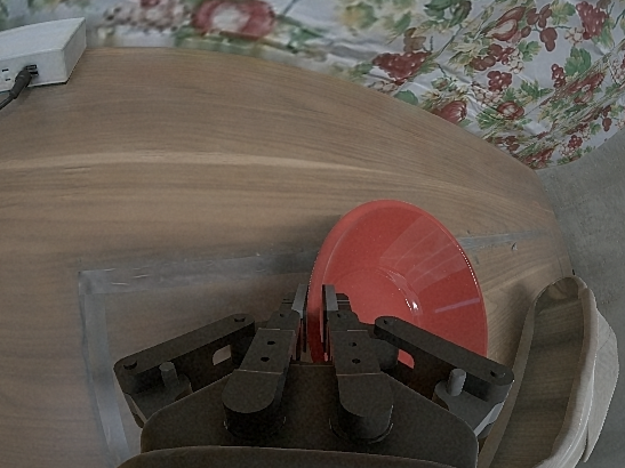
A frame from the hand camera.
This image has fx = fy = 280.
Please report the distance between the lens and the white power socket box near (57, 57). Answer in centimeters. About 15 cm
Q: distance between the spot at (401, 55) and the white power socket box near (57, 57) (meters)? About 0.42 m
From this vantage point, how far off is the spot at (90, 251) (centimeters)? About 16 cm
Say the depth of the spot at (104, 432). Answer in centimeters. About 11 cm
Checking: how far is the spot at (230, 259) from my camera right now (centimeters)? About 20 cm
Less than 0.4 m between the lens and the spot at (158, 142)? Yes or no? Yes
